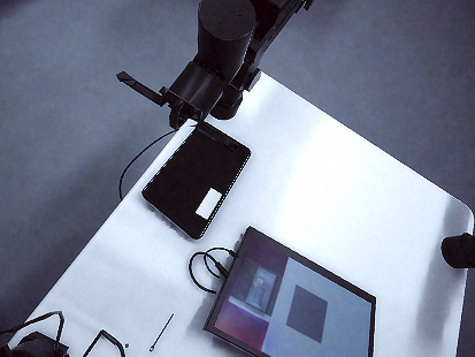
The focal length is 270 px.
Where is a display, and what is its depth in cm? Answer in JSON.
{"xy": [272, 279], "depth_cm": 45.6}
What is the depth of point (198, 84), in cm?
33.0
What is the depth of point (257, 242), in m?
0.481
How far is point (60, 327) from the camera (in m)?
0.312
